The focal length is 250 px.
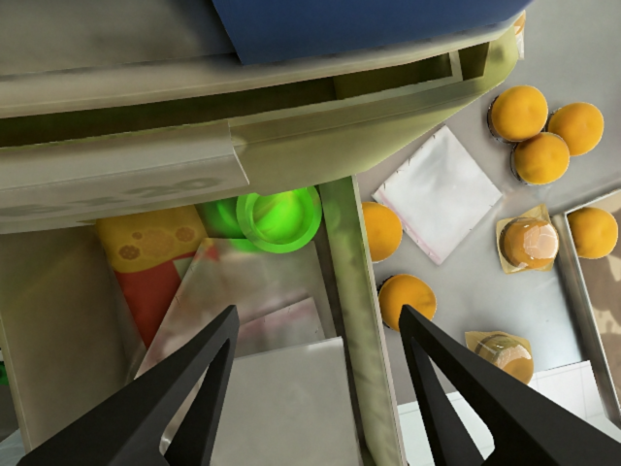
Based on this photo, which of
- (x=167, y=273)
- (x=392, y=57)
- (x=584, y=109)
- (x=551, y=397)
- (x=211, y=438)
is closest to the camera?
(x=392, y=57)

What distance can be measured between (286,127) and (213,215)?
0.627ft

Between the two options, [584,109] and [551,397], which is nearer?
[584,109]

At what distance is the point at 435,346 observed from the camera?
90 mm

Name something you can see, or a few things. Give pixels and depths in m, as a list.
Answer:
- packed round pastry [537, 247]: 0.373 m
- round yellow food [598, 233]: 0.388 m
- round domed pastry [516, 110]: 0.369 m

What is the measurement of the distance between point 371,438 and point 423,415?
182mm

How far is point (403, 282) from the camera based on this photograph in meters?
0.348

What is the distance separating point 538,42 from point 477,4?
577 millimetres

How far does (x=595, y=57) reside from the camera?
1.430ft

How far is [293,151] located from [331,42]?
29mm

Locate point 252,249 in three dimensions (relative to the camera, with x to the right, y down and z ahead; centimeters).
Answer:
(-5.3, 1.6, 22.4)

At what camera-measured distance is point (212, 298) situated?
0.699 feet

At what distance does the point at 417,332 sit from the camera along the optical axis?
0.338 ft

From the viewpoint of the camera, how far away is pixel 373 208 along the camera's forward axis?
0.337 meters

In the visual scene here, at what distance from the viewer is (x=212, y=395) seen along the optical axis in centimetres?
9.8

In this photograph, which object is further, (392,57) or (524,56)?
(524,56)

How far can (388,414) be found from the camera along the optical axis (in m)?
0.179

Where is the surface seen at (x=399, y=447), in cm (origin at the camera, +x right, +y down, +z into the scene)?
(6.2, 15.0, 17.2)
